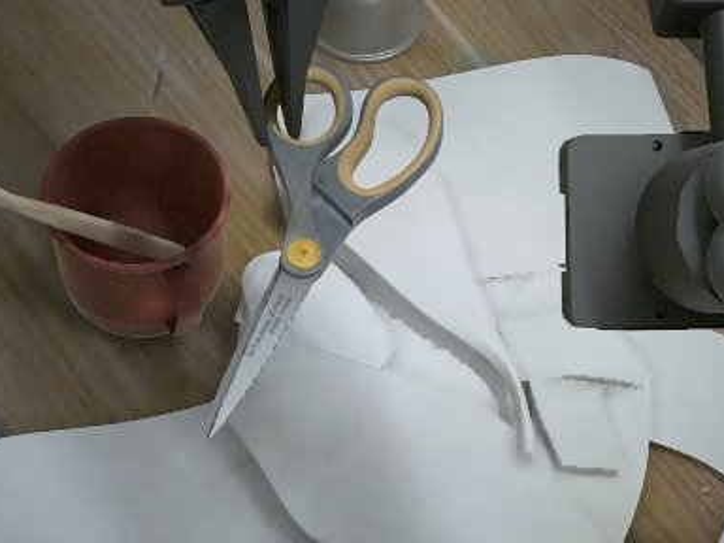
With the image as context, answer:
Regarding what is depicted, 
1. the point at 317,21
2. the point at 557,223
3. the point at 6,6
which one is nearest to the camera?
the point at 317,21

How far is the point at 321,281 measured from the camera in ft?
3.426

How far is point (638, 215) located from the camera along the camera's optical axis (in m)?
0.663

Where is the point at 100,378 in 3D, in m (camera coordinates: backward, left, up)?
(-1.031, 0.136, -0.055)

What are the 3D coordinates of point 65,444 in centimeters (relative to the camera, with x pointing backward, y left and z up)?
(-100.2, 15.0, -8.7)

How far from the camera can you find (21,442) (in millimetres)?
1001

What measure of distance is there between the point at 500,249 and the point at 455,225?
0.028 m

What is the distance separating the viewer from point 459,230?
1.081 metres

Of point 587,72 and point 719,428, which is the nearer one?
point 719,428

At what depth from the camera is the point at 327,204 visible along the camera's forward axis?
33.95 inches

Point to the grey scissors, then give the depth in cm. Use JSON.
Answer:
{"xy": [321, 180], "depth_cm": 86.2}

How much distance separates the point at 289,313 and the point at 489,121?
0.328m

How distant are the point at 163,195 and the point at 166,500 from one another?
0.586ft

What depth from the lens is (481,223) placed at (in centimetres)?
108.4

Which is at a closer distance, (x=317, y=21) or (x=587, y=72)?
(x=317, y=21)

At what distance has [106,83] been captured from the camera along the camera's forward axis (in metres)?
1.138

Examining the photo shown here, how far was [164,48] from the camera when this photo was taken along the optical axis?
3.787ft

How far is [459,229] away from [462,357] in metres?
0.079
